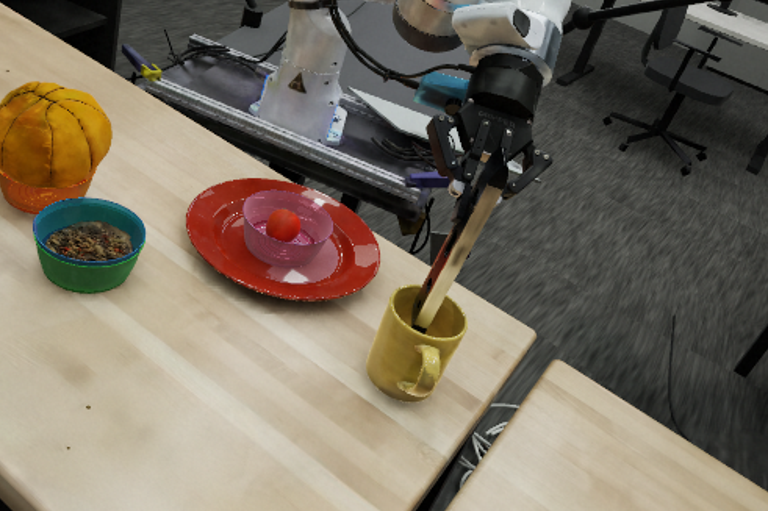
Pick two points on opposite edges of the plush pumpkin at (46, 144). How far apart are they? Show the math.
Real size ≈ 12.6 cm
Opposite edges: (33, 187), (64, 87)
Size in the image = √((64 - 33)² + (187 - 87)²) = 105 px
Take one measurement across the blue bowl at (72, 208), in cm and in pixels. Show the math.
Real size ≈ 11.9 cm
Opposite edges: (33, 232), (145, 232)
Size in the image = 145 - 33 = 112 px
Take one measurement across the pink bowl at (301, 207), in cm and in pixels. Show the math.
Real size ≈ 11.9 cm
Opposite edges: (244, 229), (333, 229)
Size in the image = 333 - 244 = 89 px
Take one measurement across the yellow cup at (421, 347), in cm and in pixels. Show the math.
Real size ≈ 8.4 cm
Opposite edges: (378, 326), (450, 362)
Size in the image = √((450 - 378)² + (362 - 326)²) = 80 px
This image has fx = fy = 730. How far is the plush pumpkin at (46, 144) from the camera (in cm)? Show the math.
Depth = focal length · real size / size in the image = 730 · 12.6 / 105 = 87.6 cm
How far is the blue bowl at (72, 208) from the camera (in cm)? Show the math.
Depth = focal length · real size / size in the image = 730 · 11.9 / 112 = 77.6 cm
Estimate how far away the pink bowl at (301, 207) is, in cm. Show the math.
Depth = focal length · real size / size in the image = 730 · 11.9 / 89 = 97.6 cm
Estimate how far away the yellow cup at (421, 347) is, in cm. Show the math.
Depth = focal length · real size / size in the image = 730 · 8.4 / 80 = 76.7 cm
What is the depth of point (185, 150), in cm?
110.6
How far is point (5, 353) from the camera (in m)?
0.702
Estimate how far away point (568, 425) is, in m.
0.832
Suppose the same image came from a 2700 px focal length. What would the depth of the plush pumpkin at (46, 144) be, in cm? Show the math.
Depth = focal length · real size / size in the image = 2700 · 12.6 / 105 = 324.0 cm
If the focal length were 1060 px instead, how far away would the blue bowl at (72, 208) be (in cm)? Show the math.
Depth = focal length · real size / size in the image = 1060 · 11.9 / 112 = 112.6 cm
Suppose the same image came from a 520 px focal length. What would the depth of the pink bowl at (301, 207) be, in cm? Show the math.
Depth = focal length · real size / size in the image = 520 · 11.9 / 89 = 69.5 cm
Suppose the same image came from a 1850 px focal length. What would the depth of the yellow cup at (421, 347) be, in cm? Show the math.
Depth = focal length · real size / size in the image = 1850 · 8.4 / 80 = 194.2 cm
